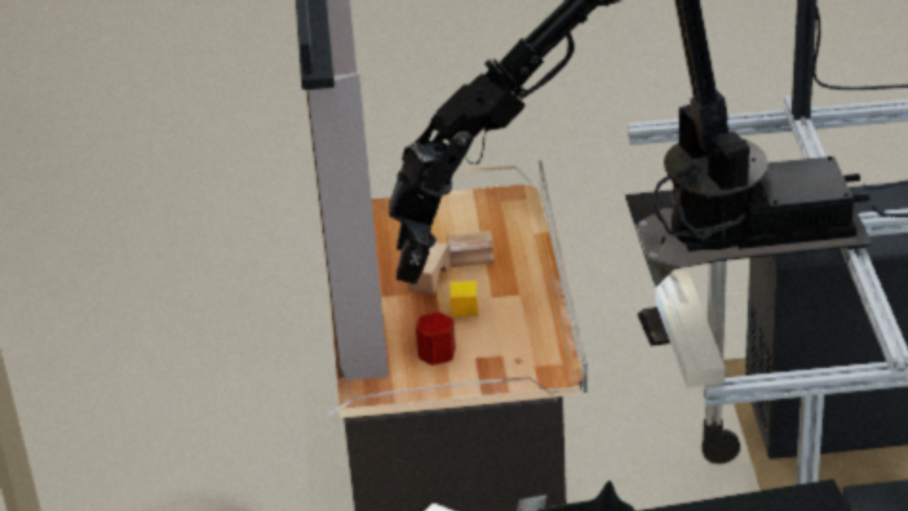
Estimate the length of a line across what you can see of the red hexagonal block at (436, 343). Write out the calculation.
True size ~ 5.4 cm
Edge pixels: (433, 313), (438, 363)
Size in the image = sqrt((438 - 433)**2 + (363 - 313)**2) = 50 px
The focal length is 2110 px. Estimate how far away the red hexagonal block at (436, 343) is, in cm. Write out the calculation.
Distance from the camera = focal length * true size / size in the image = 2110 * 5.4 / 50 = 227.9 cm
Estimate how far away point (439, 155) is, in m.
2.135
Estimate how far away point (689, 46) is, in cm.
218.2
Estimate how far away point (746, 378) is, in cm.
220.3
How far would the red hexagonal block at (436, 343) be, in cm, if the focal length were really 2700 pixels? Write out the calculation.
Distance from the camera = focal length * true size / size in the image = 2700 * 5.4 / 50 = 291.6 cm
